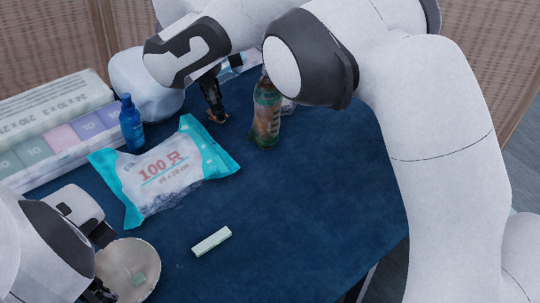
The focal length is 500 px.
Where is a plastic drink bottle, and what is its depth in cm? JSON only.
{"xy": [265, 111], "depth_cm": 100.5}
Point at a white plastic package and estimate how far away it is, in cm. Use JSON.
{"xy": [158, 166], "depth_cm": 97.1}
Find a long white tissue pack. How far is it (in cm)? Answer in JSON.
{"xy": [19, 125], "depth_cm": 96.3}
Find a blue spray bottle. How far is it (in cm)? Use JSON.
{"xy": [135, 130], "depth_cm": 100.0}
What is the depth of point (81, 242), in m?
0.498
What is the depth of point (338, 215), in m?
1.017
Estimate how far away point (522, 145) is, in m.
2.342
